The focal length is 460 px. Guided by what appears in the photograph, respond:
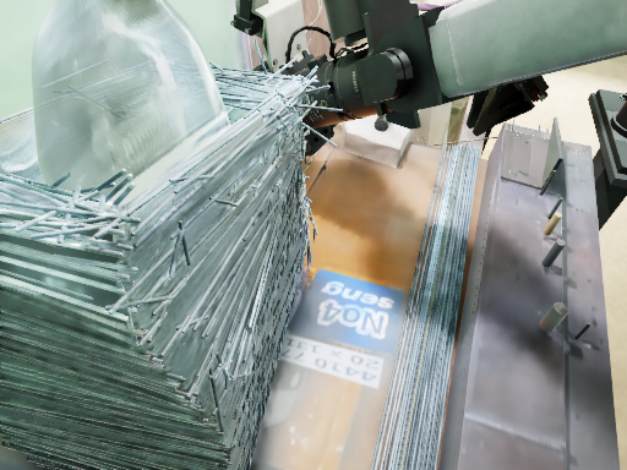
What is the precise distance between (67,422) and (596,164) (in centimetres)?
76.3

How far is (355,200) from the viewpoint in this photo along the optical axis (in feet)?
1.749

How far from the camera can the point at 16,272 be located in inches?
7.32

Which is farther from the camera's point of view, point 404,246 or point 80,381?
point 404,246

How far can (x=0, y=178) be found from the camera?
195 millimetres

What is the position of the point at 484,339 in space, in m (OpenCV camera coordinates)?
(0.133, 0.081, 0.357)

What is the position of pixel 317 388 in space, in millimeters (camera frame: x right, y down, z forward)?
(4, 126, 376)

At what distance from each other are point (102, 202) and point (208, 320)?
0.241 feet

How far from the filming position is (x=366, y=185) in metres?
0.552

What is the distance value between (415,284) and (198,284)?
11.31 inches

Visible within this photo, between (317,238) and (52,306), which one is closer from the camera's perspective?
(52,306)

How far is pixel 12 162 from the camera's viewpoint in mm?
247

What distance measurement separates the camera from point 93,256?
6.67 inches

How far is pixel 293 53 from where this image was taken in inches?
17.63

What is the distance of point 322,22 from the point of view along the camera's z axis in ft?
2.497

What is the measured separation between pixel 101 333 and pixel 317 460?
21.9cm

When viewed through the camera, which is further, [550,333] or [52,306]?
[550,333]
